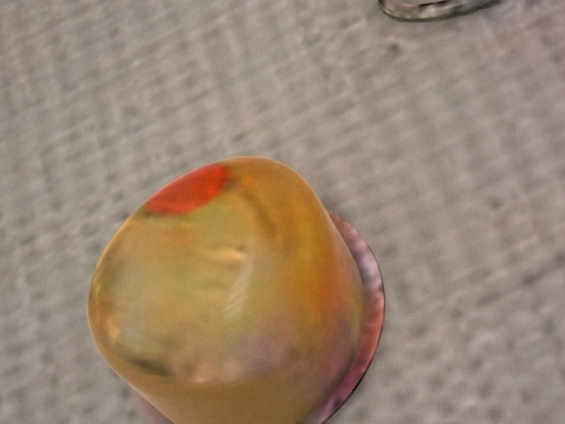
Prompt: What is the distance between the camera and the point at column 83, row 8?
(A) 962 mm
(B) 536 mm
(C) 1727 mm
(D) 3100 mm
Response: B

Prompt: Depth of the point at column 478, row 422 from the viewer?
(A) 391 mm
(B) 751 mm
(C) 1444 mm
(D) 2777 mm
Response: A

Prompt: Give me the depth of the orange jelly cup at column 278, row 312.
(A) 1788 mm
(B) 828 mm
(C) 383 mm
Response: C

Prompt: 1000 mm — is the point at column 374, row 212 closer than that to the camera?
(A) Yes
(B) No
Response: A

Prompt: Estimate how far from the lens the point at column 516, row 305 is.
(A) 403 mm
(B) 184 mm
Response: A

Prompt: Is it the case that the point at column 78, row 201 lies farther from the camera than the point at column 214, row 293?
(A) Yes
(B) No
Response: A

